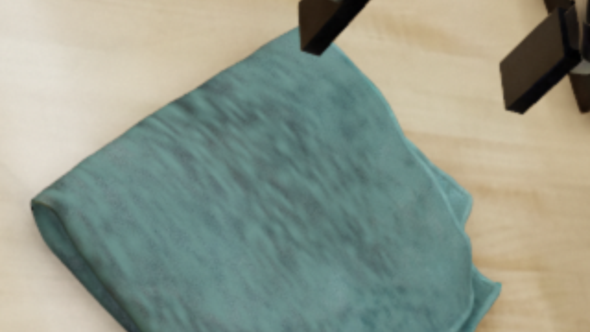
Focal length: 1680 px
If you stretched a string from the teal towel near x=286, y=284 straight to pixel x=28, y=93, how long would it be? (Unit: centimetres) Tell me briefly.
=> 15.2 cm or so.
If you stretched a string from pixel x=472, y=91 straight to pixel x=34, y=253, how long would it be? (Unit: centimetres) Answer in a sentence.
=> That's roughly 31.8 cm.
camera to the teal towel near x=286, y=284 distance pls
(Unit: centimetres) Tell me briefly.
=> Roughly 79.4 cm.
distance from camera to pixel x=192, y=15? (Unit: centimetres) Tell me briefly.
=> Estimated at 86.4 cm.
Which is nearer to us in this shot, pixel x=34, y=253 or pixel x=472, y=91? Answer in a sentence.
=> I'd say pixel x=34, y=253.
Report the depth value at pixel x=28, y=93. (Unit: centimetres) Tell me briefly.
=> 78.5 cm from the camera.
